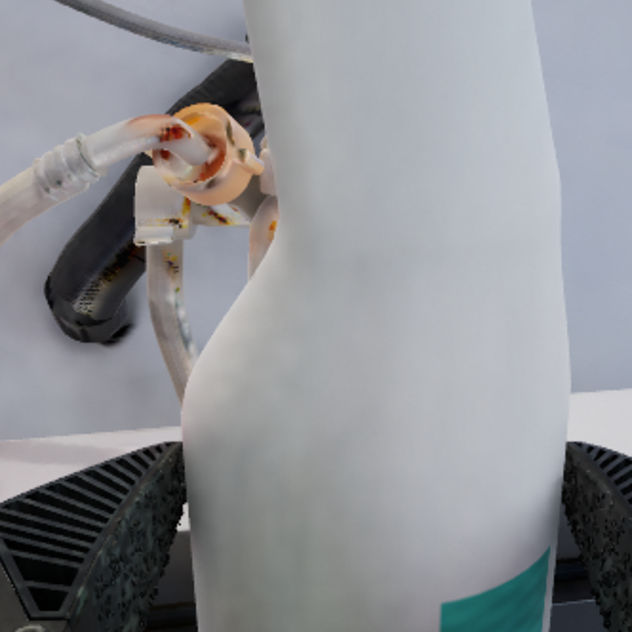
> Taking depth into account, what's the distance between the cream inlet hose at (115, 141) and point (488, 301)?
~233 millimetres
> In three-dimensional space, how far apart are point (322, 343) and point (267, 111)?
~37 millimetres
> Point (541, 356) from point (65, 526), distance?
~85 millimetres
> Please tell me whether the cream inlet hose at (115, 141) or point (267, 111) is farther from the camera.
the cream inlet hose at (115, 141)
